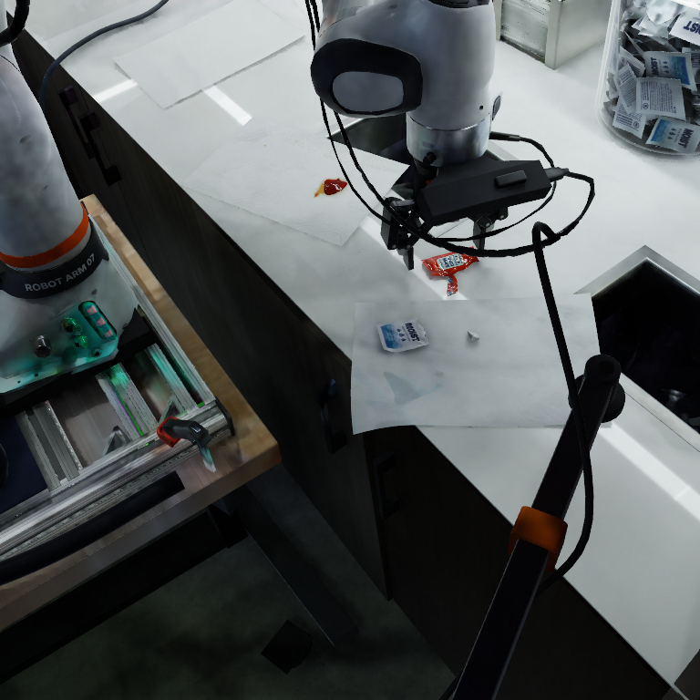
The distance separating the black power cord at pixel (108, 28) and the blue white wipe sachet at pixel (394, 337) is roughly 88.9 cm.
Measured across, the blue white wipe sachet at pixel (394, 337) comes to 5.1 cm.
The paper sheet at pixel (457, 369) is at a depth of 90.7 cm.
